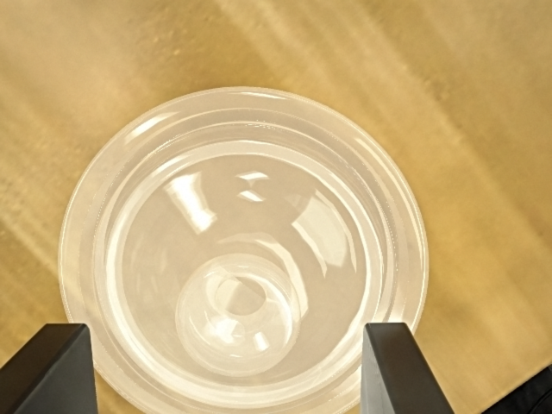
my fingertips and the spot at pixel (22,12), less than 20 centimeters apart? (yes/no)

yes

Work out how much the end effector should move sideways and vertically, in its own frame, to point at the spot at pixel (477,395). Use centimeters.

right by 6.8, down by 3.6

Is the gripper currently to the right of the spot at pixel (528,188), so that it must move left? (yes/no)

no

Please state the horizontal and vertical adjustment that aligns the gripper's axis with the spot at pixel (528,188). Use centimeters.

right by 7.6, up by 2.5

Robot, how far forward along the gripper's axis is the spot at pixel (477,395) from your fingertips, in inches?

1.9

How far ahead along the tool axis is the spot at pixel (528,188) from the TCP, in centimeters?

4.8

